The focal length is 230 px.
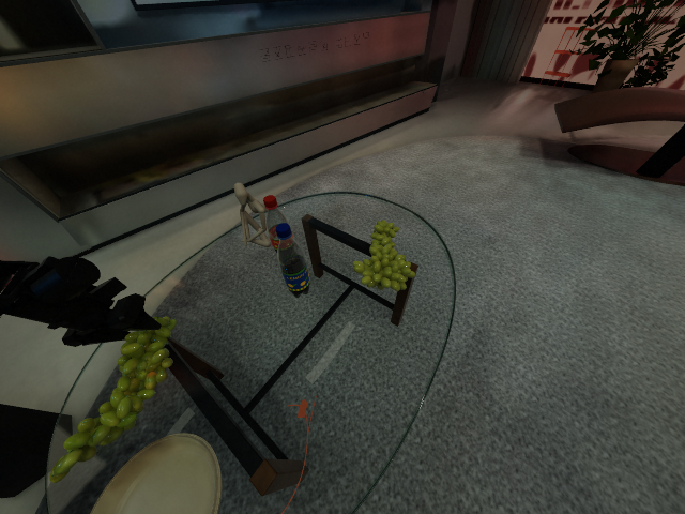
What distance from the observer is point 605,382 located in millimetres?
786

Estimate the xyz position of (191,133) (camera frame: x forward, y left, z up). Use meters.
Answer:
(1.591, 1.048, 0.855)

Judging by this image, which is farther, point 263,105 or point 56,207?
point 263,105

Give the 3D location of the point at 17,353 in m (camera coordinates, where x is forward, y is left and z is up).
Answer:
(0.965, 1.363, -0.406)

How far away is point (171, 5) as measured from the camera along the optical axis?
3.489 feet

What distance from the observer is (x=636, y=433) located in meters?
0.695

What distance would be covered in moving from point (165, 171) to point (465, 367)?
6.439 feet

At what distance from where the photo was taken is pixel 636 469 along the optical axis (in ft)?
2.111

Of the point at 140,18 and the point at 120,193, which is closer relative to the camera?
the point at 140,18

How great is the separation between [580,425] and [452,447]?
41.1 centimetres

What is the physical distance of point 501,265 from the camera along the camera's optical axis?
1.142 meters

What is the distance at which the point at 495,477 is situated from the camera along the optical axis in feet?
2.123

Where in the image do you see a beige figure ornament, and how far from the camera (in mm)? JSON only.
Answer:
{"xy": [243, 195], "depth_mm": 628}

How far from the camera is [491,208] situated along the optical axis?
1.441m

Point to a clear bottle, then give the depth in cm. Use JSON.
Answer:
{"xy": [295, 272], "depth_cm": 53.2}

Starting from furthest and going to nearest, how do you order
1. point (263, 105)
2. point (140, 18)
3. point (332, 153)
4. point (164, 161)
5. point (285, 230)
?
1. point (332, 153)
2. point (263, 105)
3. point (164, 161)
4. point (140, 18)
5. point (285, 230)

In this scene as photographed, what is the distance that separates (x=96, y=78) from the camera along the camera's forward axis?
1035 mm

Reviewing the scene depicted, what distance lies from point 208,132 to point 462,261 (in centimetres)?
188.9

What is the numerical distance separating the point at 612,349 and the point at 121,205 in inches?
94.87
